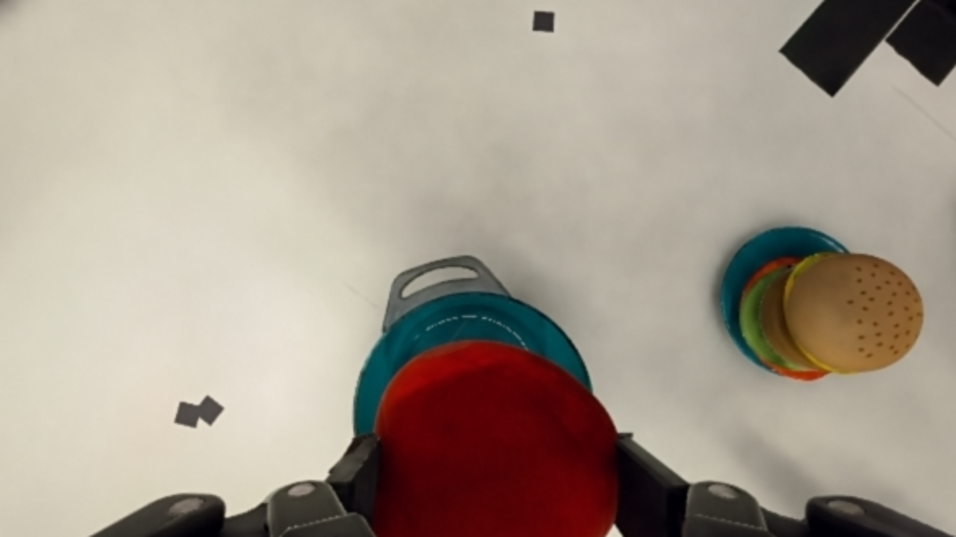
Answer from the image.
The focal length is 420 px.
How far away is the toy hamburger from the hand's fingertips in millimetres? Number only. 219
